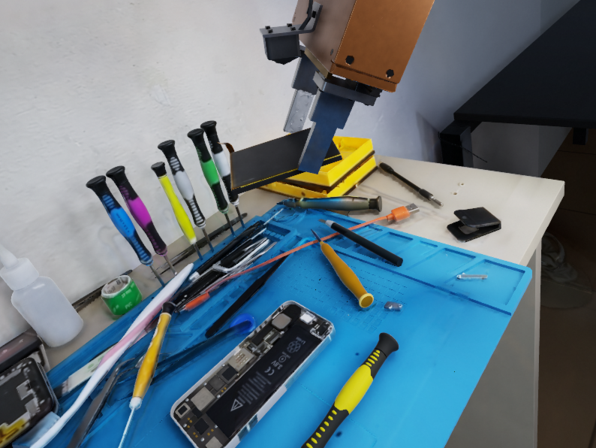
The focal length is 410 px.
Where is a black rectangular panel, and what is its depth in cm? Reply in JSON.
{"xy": [269, 158], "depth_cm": 33.4}
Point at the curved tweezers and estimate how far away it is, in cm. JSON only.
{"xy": [76, 443], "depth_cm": 28.4}
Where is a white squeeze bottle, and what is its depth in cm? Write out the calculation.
Position in the image: (50, 319)
Endpoints: (27, 286), (71, 340)
Apparent size = sqrt((71 - 27)**2 + (340 - 286)**2) = 70 px
Physical size ~ 6.8 cm
Distance = focal length * physical size / apparent size = 410 * 6.8 / 70 = 39.8 cm
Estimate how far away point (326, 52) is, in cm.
24.8
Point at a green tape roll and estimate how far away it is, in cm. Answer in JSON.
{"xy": [118, 298], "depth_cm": 40.2}
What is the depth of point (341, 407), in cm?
25.9
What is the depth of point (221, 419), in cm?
27.7
